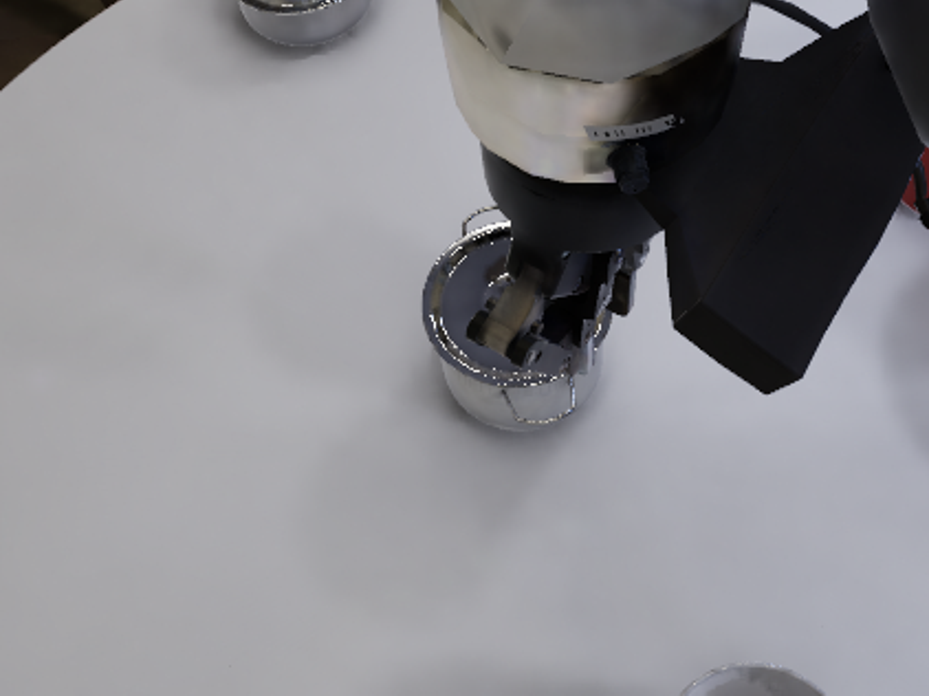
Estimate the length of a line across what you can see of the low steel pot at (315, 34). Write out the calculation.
Actual span ≈ 7.6 cm
Edges: (246, 18), (363, 18)
Apparent span = 363 − 246 = 117 px
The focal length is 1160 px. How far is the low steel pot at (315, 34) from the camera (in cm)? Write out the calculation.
Distance = focal length × actual span / apparent span = 1160 × 7.6 / 117 = 75.4 cm
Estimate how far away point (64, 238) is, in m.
0.71
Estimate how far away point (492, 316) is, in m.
0.41
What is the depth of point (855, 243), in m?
0.33
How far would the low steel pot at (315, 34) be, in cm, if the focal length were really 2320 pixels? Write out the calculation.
Distance = focal length × actual span / apparent span = 2320 × 7.6 / 117 = 150.7 cm
